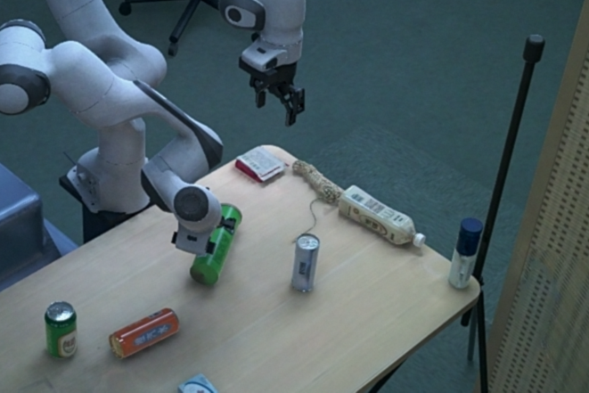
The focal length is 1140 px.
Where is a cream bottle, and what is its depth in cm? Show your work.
Location: (355, 209)
Endpoints: (341, 195), (415, 238)
Apparent size = √((415 - 341)² + (238 - 195)²) = 86 px
Physical size ≈ 20.5 cm
Depth = focal length × physical size / apparent size = 1140 × 20.5 / 86 = 271.7 cm
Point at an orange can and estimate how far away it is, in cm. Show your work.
Location: (159, 330)
Endpoints: (111, 349), (177, 316)
Apparent size = √((177 - 111)² + (349 - 316)²) = 74 px
Physical size ≈ 15.4 cm
Depth = focal length × physical size / apparent size = 1140 × 15.4 / 74 = 237.2 cm
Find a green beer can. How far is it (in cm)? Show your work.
Location: (65, 343)
Endpoints: (61, 301), (61, 358)
Apparent size = 358 - 301 = 57 px
Physical size ≈ 12.1 cm
Depth = focal length × physical size / apparent size = 1140 × 12.1 / 57 = 242.0 cm
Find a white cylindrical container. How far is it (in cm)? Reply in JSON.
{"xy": [463, 249], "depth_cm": 251.4}
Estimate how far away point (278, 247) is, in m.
2.673
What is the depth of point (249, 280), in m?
2.585
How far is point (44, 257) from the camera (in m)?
2.842
